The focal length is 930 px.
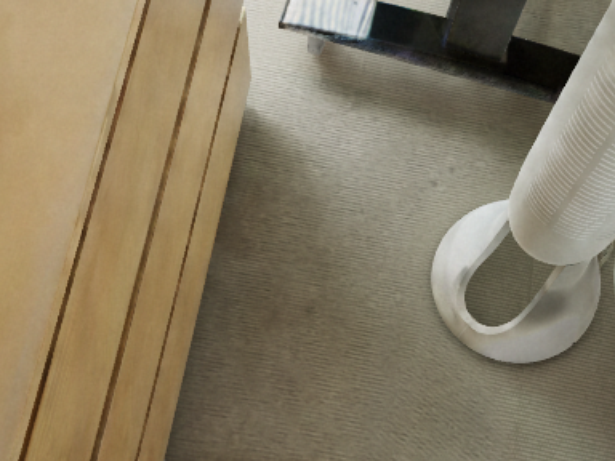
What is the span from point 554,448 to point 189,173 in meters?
0.687

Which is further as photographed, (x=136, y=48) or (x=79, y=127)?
(x=136, y=48)

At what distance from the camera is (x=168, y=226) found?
1009mm

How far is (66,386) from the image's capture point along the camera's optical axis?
0.714m

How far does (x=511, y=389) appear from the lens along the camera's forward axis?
1389mm

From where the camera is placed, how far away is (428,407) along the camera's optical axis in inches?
54.26

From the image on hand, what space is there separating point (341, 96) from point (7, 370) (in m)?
1.017

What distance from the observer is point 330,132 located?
152.9cm

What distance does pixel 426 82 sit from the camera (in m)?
1.562

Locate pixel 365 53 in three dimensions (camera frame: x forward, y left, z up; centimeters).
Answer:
(157.8, -9.9, 29.9)

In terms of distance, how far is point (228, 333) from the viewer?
141.1cm

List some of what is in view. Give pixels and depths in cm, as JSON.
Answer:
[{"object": "white fan", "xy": [598, 196], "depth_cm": 94.4}]

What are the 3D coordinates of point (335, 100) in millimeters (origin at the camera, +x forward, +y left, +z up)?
(1548, -46, 216)

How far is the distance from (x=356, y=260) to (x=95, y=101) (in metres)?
0.816

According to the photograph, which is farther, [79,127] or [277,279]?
[277,279]

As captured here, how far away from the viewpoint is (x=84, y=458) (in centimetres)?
81.5

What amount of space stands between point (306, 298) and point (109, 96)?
78.6cm
